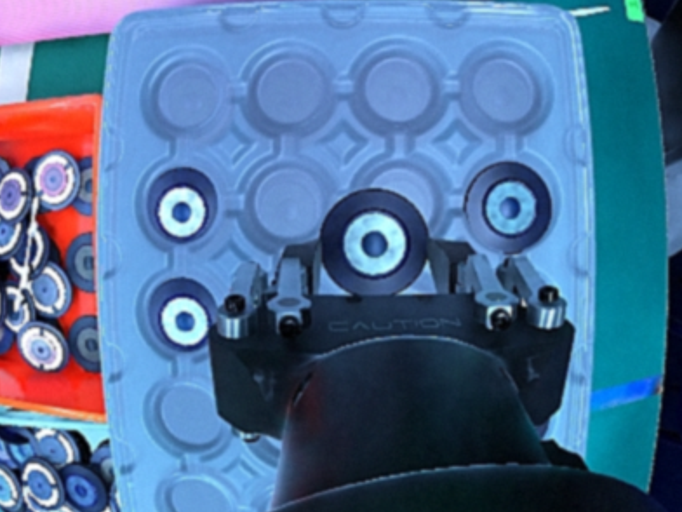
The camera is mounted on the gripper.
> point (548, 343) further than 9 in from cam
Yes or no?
No
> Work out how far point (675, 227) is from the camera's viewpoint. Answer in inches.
34.3 in
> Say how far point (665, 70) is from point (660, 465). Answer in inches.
47.0 in
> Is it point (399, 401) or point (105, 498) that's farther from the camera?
Point (105, 498)
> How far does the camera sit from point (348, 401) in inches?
3.1 in
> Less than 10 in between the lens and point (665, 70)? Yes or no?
No
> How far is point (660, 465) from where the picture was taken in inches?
45.9 in
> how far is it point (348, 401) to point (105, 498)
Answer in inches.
15.2 in
